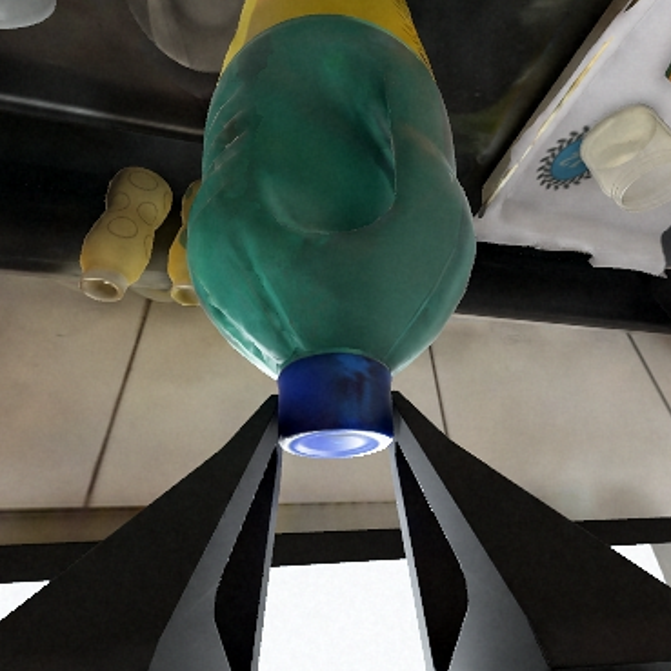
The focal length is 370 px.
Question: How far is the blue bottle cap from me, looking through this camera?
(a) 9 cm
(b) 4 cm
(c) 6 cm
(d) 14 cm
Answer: a

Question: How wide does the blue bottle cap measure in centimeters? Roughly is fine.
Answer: 3 cm

